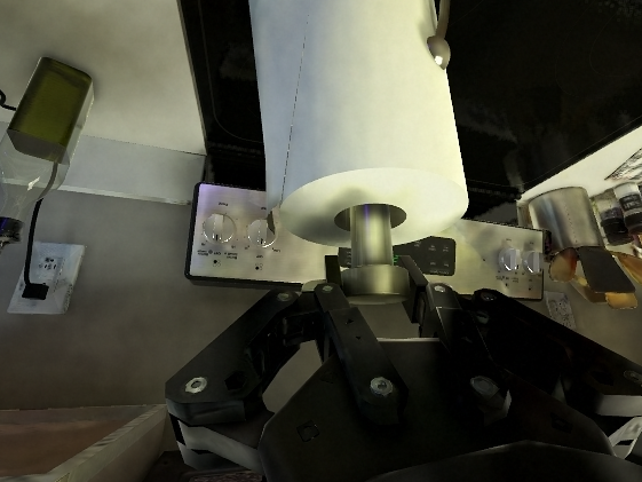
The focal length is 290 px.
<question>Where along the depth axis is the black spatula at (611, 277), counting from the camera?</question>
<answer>55.6 centimeters</answer>
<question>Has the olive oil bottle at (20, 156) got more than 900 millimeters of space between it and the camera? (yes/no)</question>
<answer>No</answer>
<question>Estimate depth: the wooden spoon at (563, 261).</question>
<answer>60.2 centimeters</answer>
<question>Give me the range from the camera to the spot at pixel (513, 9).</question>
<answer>34.3 centimeters</answer>
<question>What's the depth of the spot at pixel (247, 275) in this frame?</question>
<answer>48.4 centimeters</answer>
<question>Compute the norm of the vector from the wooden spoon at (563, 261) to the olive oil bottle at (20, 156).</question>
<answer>93.5 centimeters</answer>
